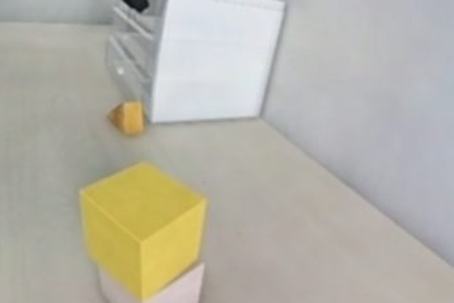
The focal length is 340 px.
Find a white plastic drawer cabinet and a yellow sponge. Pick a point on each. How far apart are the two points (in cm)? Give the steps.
White plastic drawer cabinet: at (211, 70), depth ~ 57.8 cm
Yellow sponge: at (134, 114), depth ~ 50.0 cm
Difference in the image plane ~ 13.5 cm
Depth difference = 57.8 - 50.0 = 7.8 cm
Distance = sqrt(difference in the image plane**2 + depth difference**2) = sqrt(13.5**2 + 7.8**2) = 15.6 cm
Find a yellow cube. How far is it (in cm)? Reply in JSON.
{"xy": [119, 232], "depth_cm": 17.1}
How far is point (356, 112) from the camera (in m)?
0.490
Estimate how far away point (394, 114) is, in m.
0.436
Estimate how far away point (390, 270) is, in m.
0.339
